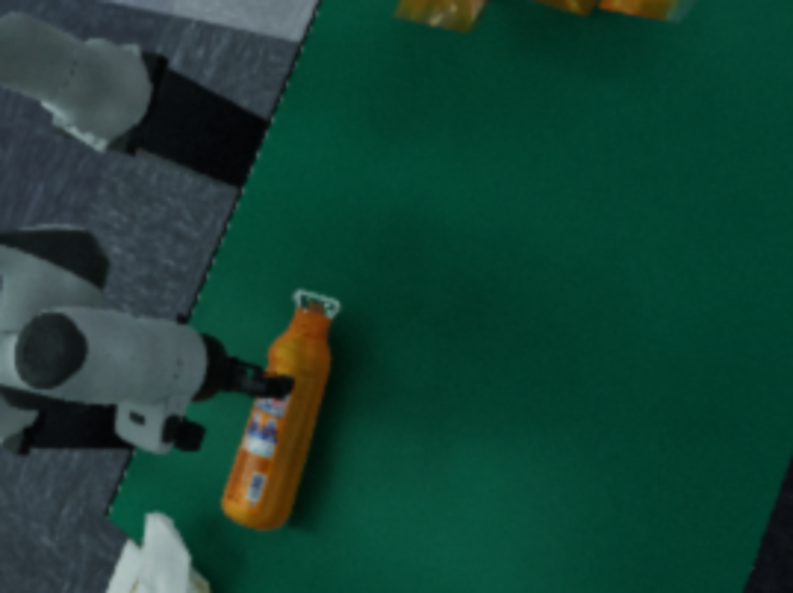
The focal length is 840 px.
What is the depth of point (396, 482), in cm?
101.3
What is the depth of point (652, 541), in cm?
85.1
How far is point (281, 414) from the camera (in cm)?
104.2
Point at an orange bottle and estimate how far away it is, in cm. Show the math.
Location: (281, 435)
Opposite edges: (249, 527), (317, 313)
Size in the image = sqrt((317 - 249)^2 + (527 - 313)^2) = 225 px
Physical size: about 27.2 cm
Depth = focal length * physical size / size in the image = 840 * 27.2 / 225 = 101.5 cm
